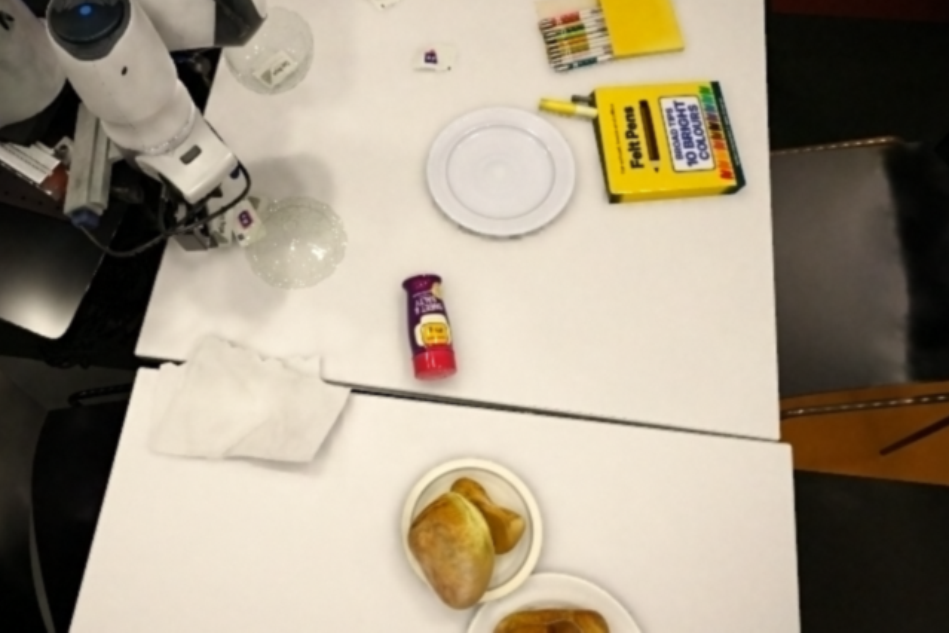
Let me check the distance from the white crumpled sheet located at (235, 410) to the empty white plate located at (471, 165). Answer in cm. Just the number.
43.1

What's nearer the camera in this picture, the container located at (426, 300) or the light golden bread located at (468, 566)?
light golden bread

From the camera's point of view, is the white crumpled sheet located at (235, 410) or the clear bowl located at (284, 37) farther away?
clear bowl

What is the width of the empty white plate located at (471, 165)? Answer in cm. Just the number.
18.9

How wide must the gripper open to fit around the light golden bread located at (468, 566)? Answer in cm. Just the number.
8.1

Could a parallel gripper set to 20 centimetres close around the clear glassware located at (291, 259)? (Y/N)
Y

